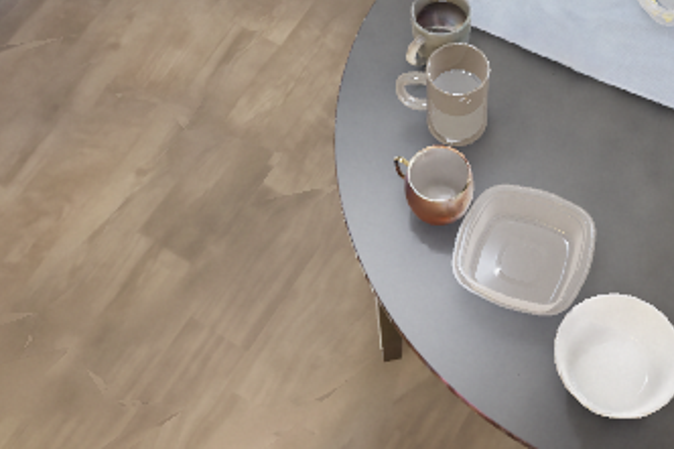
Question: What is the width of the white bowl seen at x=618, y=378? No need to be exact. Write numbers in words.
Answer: Sixteen centimetres.

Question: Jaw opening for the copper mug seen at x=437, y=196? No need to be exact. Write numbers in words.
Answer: Ten centimetres.

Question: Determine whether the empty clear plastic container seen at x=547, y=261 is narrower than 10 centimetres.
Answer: No.

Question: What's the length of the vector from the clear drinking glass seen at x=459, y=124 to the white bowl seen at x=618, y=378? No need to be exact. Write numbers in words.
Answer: Forty-one centimetres.

